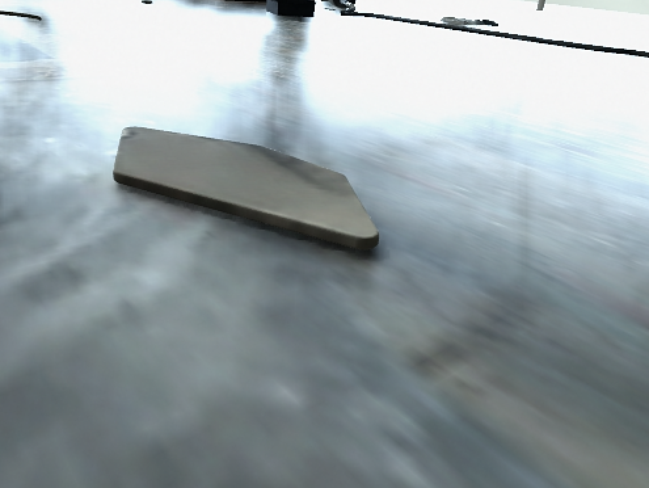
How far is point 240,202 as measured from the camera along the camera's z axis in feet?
0.538

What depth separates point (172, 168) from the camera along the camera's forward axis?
7.30 inches

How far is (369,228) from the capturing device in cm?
15.5

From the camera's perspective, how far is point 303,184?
0.183 m

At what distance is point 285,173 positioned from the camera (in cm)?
19.0

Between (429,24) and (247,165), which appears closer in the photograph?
(247,165)

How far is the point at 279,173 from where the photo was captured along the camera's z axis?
190mm

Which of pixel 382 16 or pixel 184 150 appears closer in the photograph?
pixel 184 150

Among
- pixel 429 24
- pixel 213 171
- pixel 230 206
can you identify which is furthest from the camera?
pixel 429 24

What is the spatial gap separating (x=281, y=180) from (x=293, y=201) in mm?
18

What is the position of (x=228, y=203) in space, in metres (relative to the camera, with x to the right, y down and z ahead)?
(-0.029, -0.012, 0.164)

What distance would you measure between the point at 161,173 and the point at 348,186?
0.203ft

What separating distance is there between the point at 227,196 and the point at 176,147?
51 mm

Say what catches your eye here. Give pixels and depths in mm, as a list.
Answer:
- grinder cord [627, 51]: 747 mm
- flat scrap [296, 189]: 178 mm

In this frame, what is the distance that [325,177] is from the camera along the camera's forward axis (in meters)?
0.190

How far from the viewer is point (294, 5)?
2.699ft

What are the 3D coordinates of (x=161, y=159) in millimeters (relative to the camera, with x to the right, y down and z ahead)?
(-58, -30, 193)
